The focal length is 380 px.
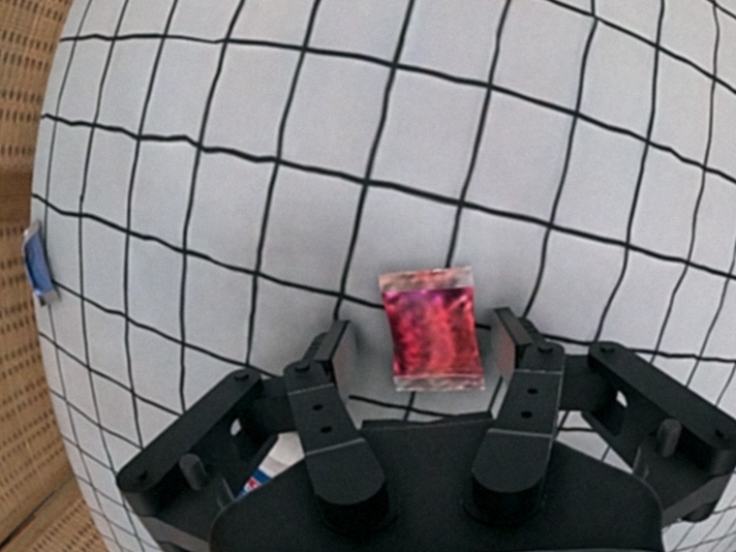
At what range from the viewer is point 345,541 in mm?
52

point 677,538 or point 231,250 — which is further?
point 677,538

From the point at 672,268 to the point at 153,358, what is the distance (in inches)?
10.23

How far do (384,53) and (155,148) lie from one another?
112 millimetres

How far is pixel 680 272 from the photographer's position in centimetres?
13.1

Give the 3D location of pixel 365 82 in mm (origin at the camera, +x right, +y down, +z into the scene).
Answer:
(-3, -74, 132)

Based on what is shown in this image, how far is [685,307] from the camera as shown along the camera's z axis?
0.449ft

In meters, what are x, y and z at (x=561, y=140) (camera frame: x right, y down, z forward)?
(0.076, -0.053, 0.127)

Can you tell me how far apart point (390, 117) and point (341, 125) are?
19 mm

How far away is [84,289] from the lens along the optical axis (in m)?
0.174

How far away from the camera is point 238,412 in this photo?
0.315 ft

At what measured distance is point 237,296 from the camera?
160 mm

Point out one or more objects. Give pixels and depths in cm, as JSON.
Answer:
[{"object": "blue wrapped candy", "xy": [31, 253], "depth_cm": 16.6}, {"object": "red wrapped candy", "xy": [425, 320], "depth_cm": 14.0}]

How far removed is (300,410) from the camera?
0.082m

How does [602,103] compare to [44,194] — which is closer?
[602,103]

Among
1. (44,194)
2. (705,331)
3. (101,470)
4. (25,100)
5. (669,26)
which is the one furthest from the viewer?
(25,100)

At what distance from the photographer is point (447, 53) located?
0.125 meters

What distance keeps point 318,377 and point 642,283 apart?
0.460 ft
